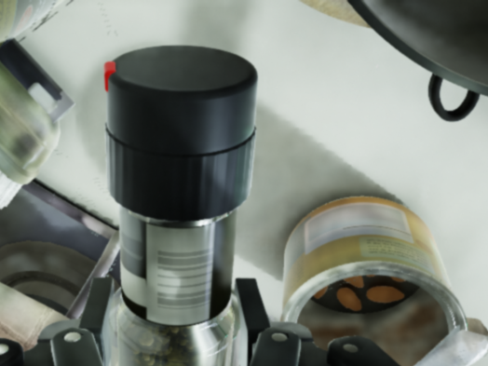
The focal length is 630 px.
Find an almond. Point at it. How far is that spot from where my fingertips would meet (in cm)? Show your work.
Where the fingertips would meet: at (175, 298), depth ≈ 22.1 cm
Almond: at (379, 296), depth ≈ 35.1 cm
Forward = object depth - fingertip depth = 35.1 - 22.1 = 13.0 cm
Right of the fingertips ≈ 11.4 cm
Down from the fingertips ≈ 1.9 cm
Total distance = sqrt(forward^2 + right^2 + down^2) = sqrt(13.0^2 + 11.4^2 + 1.9^2) = 17.4 cm
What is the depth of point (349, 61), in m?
0.300
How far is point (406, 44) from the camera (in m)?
0.159
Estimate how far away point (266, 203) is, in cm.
34.5
